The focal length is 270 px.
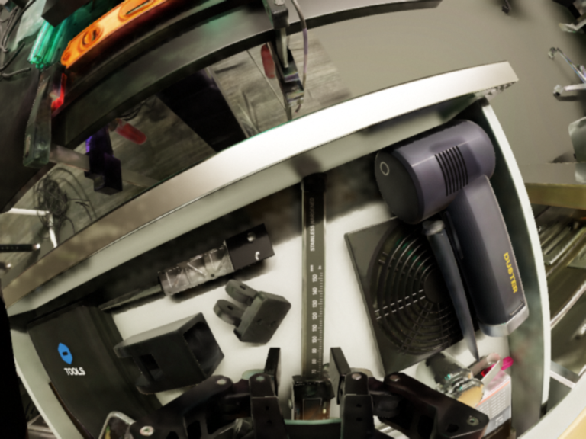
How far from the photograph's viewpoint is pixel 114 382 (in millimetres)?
166

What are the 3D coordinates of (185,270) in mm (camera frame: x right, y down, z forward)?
(-80, 38, 184)

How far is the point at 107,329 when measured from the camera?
0.182 meters

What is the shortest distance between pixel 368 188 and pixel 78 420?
0.398 meters

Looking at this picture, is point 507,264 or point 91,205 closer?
point 507,264

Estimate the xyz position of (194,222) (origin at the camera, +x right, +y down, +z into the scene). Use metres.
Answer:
(-0.071, 0.002, 0.181)

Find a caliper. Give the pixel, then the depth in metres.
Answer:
(315, 376), 0.188 metres

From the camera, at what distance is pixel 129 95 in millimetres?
183

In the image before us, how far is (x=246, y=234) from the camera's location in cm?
18.2

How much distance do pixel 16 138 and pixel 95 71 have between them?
0.162 meters

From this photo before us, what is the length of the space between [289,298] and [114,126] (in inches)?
11.96

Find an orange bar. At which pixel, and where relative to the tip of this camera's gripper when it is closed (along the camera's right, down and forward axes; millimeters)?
(84, 53), offset (-198, -243, -3)

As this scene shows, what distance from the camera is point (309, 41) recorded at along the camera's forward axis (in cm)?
101.7

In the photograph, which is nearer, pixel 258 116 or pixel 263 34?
pixel 263 34

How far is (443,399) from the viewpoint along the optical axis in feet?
0.267

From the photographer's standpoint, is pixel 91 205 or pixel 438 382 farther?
pixel 91 205

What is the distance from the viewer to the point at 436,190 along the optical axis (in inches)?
5.63

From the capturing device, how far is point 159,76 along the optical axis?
183 mm

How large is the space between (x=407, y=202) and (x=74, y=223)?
4.725 ft
